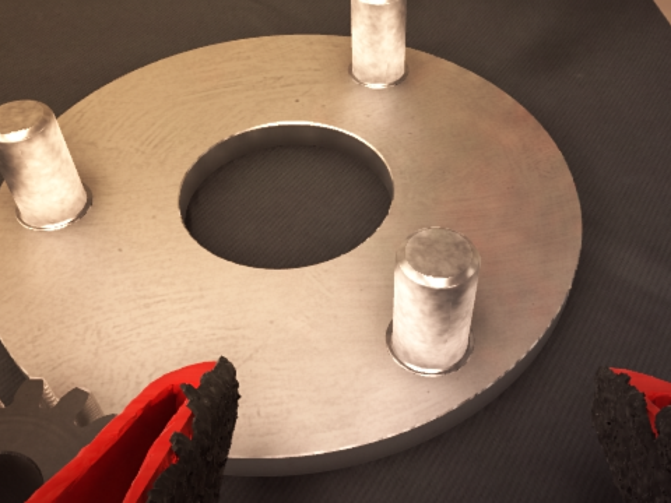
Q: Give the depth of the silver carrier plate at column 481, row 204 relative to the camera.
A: about 0.165m
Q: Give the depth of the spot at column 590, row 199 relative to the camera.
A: about 0.176m
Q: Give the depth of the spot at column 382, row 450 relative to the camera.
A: about 0.130m
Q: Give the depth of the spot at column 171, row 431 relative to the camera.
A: about 0.076m
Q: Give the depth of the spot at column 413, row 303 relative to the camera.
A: about 0.123m
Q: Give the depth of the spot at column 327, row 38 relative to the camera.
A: about 0.216m
